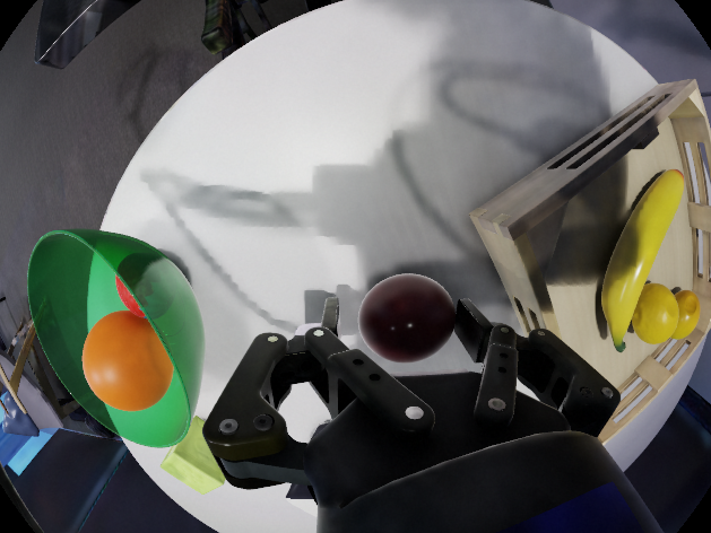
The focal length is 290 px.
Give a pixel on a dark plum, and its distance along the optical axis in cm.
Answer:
(387, 323), 14.2 cm

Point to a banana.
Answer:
(666, 200)

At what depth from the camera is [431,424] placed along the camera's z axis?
0.07 metres

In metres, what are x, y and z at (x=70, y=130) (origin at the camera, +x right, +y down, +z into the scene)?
(-1.369, -0.656, 0.773)

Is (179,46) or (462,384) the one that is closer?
(462,384)

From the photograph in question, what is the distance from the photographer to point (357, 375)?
0.08 meters

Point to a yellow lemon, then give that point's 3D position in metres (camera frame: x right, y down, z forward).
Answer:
(652, 304), at (0.262, 0.033, 0.154)

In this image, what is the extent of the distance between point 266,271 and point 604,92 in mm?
305

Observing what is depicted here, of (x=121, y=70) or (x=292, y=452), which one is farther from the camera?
(x=121, y=70)

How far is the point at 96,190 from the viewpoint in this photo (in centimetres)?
86.6

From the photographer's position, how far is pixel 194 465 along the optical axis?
7.17 inches

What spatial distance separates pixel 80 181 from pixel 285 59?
143.6 cm

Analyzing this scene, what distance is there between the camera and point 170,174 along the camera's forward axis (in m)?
0.17

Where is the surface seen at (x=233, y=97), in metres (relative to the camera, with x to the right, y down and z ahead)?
(-0.079, -0.109, 0.151)

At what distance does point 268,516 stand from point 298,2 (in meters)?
1.35

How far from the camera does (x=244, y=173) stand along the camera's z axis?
0.17 metres

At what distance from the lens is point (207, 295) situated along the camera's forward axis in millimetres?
190

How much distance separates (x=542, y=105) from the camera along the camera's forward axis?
0.491 feet

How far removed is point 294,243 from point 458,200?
0.11m
